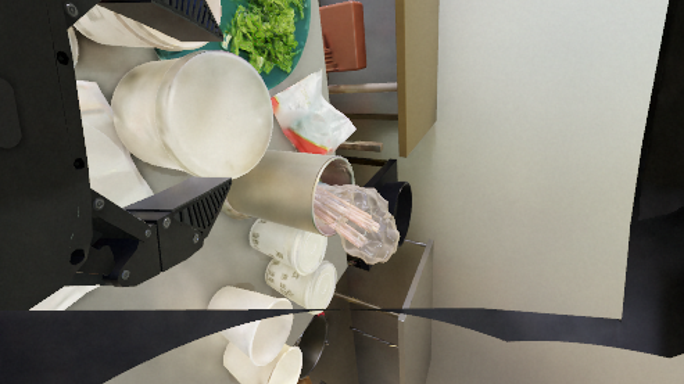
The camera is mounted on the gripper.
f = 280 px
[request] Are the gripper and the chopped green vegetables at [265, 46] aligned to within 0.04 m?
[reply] No.
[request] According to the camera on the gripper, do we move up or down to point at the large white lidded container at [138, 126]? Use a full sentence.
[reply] In the gripper's camera frame, the direction toward the large white lidded container at [138, 126] is down.
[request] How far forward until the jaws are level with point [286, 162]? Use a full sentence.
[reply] Moving straight along its axis, the tool tip reaches the level of point [286, 162] after 0.142 m.
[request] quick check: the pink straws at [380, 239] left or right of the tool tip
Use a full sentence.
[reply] In this image, the pink straws sit on the gripper's right.
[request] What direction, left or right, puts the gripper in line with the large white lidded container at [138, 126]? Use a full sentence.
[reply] To bring the tool in line with the large white lidded container at [138, 126], nudge it left.
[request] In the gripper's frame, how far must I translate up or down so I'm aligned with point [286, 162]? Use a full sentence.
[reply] For the arm to point straight at point [286, 162], its up/down shift in the end effector's frame is 0.061 m down.
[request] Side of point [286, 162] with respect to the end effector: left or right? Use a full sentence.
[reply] For alignment with point [286, 162], the direction of travel is right.
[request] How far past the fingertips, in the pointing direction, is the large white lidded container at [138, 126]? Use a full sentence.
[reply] The along-axis distance from the fingertips to the large white lidded container at [138, 126] works out to 0.043 m.
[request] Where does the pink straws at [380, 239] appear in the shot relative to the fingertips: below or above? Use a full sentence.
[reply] The pink straws at [380, 239] appears below the fingertips in the shot.
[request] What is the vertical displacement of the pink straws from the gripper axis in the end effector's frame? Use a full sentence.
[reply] The gripper's vertical error to the pink straws, expressed in its own frame, is 0.138 m down.
